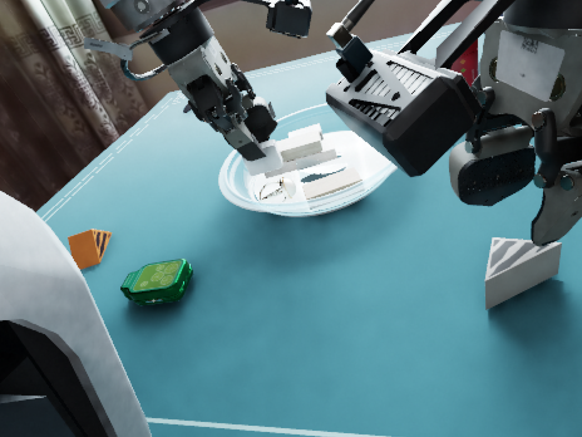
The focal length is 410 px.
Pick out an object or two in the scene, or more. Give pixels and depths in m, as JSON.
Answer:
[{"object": "white striped triangle block", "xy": [502, 279], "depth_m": 0.262}, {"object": "white wooden block", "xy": [326, 155], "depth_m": 0.482}, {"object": "green case", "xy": [177, 278], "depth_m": 0.380}, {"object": "orange triangle block", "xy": [85, 253], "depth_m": 0.479}]

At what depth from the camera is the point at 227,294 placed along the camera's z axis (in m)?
0.37

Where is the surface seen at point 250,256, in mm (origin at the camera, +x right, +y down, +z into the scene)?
(-39, 38, 403)

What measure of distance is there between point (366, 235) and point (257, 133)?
175 mm

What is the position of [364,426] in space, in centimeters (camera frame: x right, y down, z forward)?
(4.4, 12.5, 24.4)

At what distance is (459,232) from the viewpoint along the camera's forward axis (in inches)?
13.43

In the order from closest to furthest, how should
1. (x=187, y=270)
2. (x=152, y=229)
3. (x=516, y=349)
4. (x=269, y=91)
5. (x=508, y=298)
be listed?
(x=516, y=349), (x=508, y=298), (x=187, y=270), (x=152, y=229), (x=269, y=91)

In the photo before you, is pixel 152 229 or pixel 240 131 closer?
pixel 240 131

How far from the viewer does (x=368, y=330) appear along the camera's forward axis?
295 mm

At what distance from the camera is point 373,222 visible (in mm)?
385

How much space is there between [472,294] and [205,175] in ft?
1.28

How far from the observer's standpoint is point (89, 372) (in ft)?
0.48

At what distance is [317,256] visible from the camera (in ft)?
1.22

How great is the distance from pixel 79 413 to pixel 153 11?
306 millimetres

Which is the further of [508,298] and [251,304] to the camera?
[251,304]

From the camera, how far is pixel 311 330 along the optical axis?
1.020 feet

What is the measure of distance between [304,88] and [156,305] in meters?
0.47

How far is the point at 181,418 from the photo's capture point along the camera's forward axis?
288 millimetres
